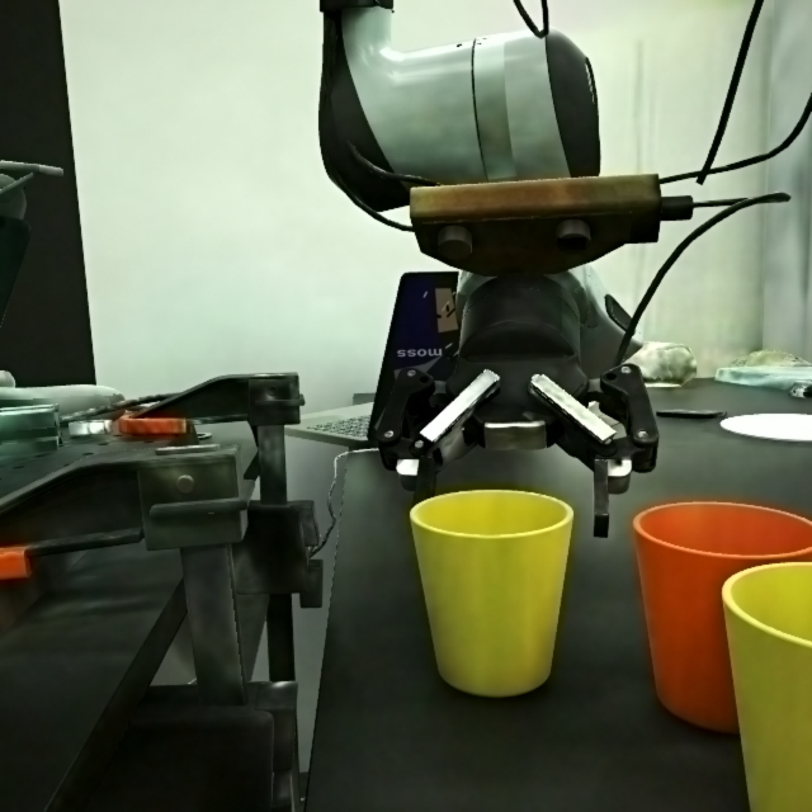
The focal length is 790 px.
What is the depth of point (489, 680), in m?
0.363
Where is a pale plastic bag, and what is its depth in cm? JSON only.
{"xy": [775, 360], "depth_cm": 142.4}
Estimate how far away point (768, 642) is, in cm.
24.4
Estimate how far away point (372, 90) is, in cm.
49.4
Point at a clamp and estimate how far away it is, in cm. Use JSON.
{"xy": [273, 571], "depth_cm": 46.5}
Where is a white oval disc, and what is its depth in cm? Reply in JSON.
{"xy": [749, 423], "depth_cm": 98.4}
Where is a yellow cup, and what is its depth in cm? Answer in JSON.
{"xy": [466, 569], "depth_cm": 34.9}
